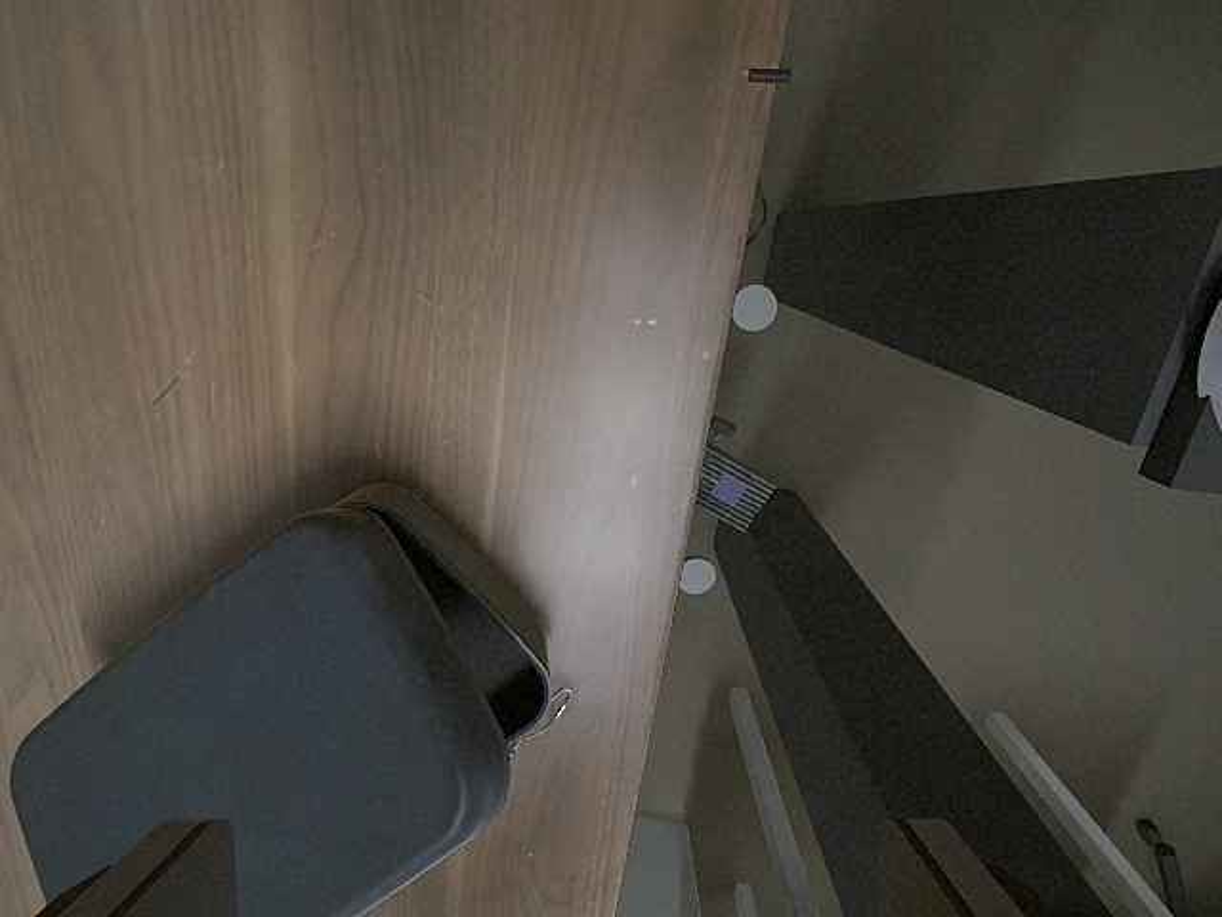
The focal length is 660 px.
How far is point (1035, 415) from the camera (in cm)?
125.3
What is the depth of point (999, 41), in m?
1.05
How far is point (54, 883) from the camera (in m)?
0.30
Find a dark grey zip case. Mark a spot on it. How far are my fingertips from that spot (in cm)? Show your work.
Where the fingertips would meet: pixel (561, 853), depth ~ 9.3 cm
Dark grey zip case: pixel (287, 665), depth ~ 27.3 cm
Ahead = object depth - fingertip depth = 27.3 - 9.3 = 18.0 cm
Right of the fingertips ~ -12.7 cm
Down from the fingertips ~ 3.0 cm
Straight-line distance = sqrt(ahead**2 + right**2 + down**2) = sqrt(18.0**2 + (-12.7)**2 + 3.0**2) = 22.2 cm
